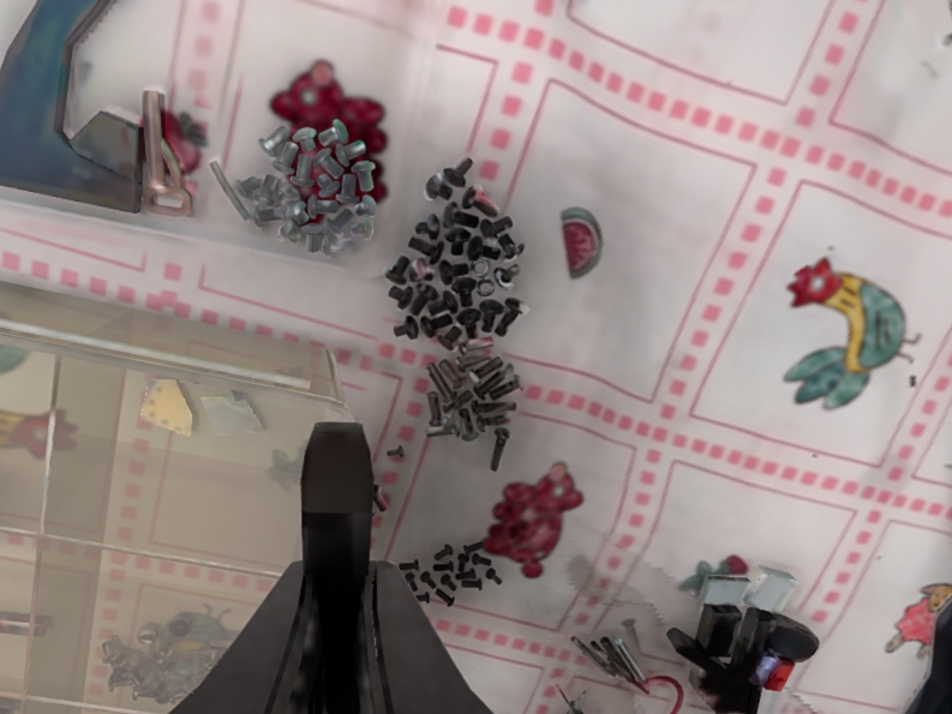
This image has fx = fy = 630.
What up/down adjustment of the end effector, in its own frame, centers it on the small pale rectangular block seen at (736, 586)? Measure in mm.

The up/down offset of the small pale rectangular block seen at (736, 586) from the tool axis, in gripper coordinates, is 72 mm down.

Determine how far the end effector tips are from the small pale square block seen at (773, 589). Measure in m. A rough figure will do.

The small pale square block seen at (773, 589) is 0.17 m away.

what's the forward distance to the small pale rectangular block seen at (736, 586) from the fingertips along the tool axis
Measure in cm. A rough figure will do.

Roughly 8 cm ahead of the tips.

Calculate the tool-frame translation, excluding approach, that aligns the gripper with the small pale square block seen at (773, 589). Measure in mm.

The in-plane displacement from the gripper axis to the small pale square block seen at (773, 589) amounts to 130 mm right and 72 mm down.

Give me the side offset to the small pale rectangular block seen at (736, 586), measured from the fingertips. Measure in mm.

Estimate: 119 mm right.

